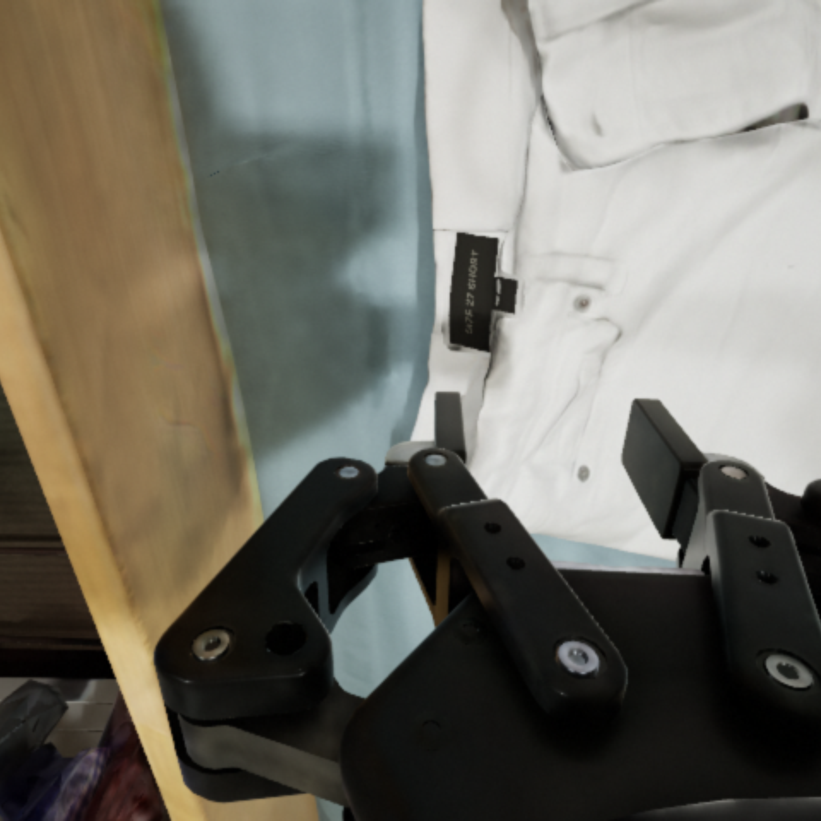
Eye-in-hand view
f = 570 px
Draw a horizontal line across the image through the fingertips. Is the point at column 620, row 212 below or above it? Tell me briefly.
The point at column 620, row 212 appears above the fingertips in the image.
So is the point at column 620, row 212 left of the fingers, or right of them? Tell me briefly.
The answer is right.
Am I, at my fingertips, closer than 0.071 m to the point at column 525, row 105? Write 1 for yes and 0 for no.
0
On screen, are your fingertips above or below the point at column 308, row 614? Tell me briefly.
In the image, the fingertips are above the point at column 308, row 614.
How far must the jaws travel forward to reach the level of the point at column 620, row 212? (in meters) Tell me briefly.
About 0.147 m along the axis.
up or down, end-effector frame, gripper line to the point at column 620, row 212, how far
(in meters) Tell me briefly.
Nudge it 0.042 m up.
